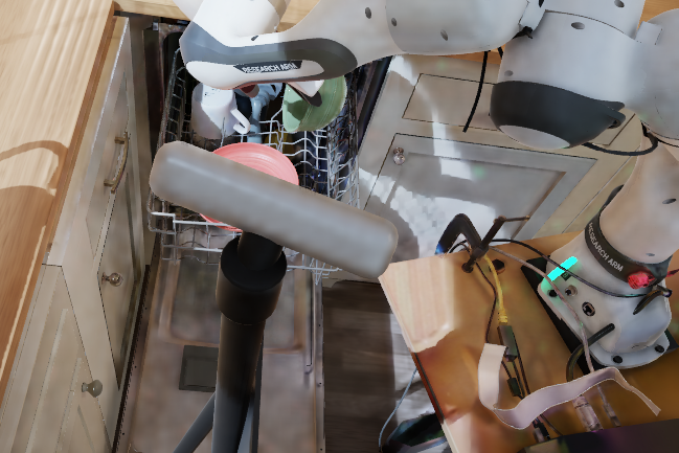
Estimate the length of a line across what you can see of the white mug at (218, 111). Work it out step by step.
Physical size ≈ 9.9 cm
Endpoints: (191, 110), (240, 112)
Size in pixels = √((240 - 191)² + (112 - 110)²) = 49 px
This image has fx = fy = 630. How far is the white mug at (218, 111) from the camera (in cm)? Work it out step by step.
Distance from the camera = focal length × physical size / size in pixels = 630 × 9.9 / 49 = 127.3 cm
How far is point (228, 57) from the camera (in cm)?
73.5
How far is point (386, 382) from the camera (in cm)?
176.2
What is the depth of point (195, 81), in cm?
188.2
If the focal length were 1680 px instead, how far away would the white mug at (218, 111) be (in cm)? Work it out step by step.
Distance from the camera = focal length × physical size / size in pixels = 1680 × 9.9 / 49 = 339.4 cm
